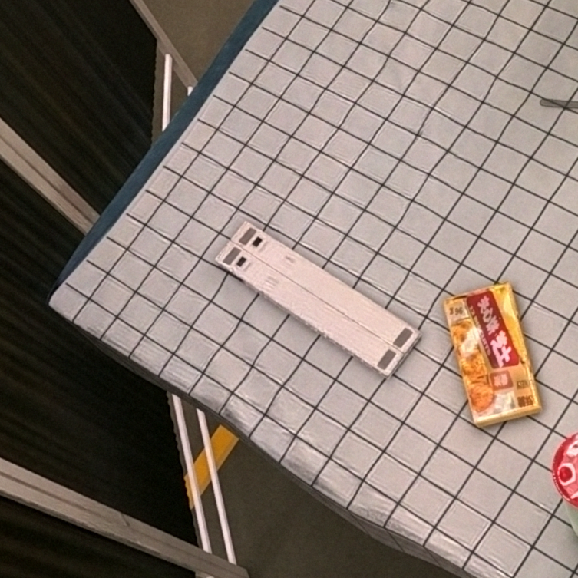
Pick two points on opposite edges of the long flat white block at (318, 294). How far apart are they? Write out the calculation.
Real size ≈ 6.4 cm
Endpoints: (301, 322), (332, 275)
Size in the image = sqrt((332 - 301)^2 + (322 - 275)^2) = 56 px
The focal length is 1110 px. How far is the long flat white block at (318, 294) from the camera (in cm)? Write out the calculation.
Distance from the camera = focal length * real size / size in the image = 1110 * 6.4 / 56 = 126.9 cm
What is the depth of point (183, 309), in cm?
133.4
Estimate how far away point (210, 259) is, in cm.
134.9
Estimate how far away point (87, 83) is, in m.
1.829
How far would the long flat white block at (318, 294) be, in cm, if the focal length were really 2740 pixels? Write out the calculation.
Distance from the camera = focal length * real size / size in the image = 2740 * 6.4 / 56 = 313.1 cm
